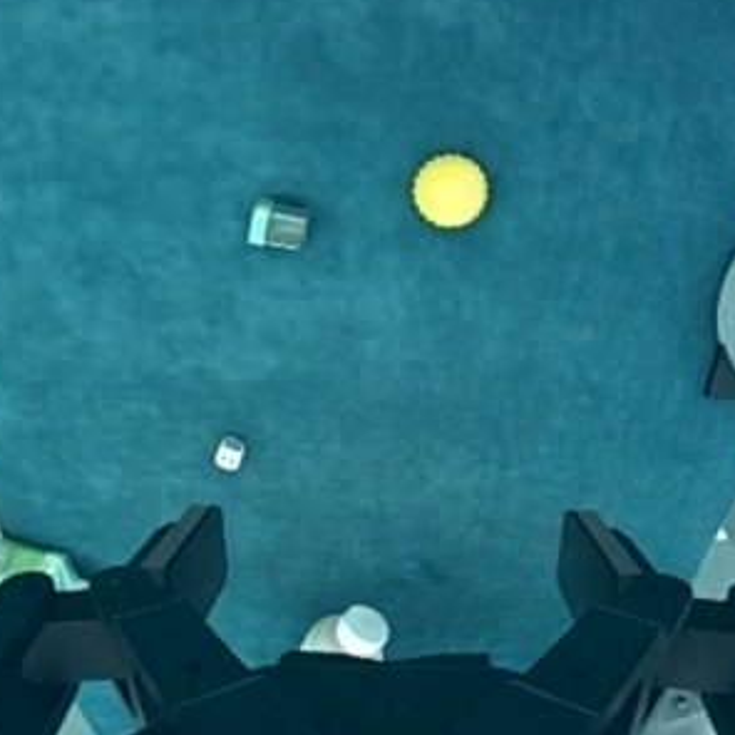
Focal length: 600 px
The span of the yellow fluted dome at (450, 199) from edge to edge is 0.045 meters.
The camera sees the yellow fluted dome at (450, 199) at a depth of 0.342 meters.
